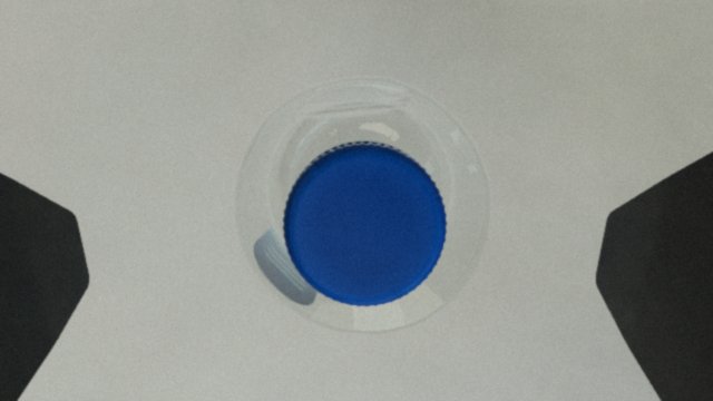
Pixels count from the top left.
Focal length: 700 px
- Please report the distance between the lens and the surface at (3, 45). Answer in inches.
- Measured from the camera, the surface at (3, 45) is 11 inches away.
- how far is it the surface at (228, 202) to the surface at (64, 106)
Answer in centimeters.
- The direct distance between the surface at (228, 202) and the surface at (64, 106) works out to 7 centimeters.
